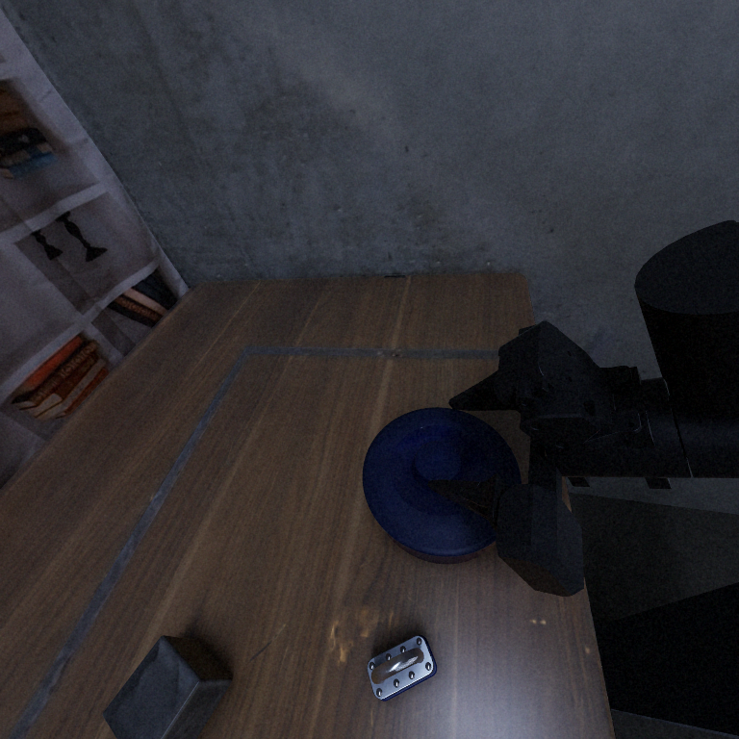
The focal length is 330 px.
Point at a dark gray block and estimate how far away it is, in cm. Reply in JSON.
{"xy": [156, 689], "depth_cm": 24.6}
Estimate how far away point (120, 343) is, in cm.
65.2
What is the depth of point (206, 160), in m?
0.589
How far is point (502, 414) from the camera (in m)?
0.418
